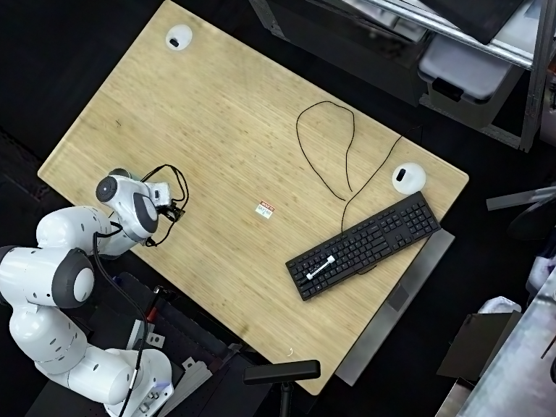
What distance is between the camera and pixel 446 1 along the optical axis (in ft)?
6.837

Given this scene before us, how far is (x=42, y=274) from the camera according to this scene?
1322 mm

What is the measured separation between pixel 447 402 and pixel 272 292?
0.574m

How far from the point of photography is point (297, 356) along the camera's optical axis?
1.933m

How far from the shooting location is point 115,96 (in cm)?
233.4

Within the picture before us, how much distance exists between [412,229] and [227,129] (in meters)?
0.679

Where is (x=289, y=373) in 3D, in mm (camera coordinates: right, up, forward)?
(26, -358, 1471)

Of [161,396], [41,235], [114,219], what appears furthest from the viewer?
[161,396]

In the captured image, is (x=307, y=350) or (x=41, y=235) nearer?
(x=41, y=235)

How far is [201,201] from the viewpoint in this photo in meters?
2.141

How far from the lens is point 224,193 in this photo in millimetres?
2126

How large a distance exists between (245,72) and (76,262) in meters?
1.075

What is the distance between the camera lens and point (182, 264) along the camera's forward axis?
210.5 cm

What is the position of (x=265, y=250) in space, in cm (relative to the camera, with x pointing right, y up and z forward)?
(-3.8, -12.5, 204.1)

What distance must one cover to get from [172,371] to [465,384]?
806 mm

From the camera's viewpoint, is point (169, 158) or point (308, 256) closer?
point (308, 256)

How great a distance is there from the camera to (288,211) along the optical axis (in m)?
2.052
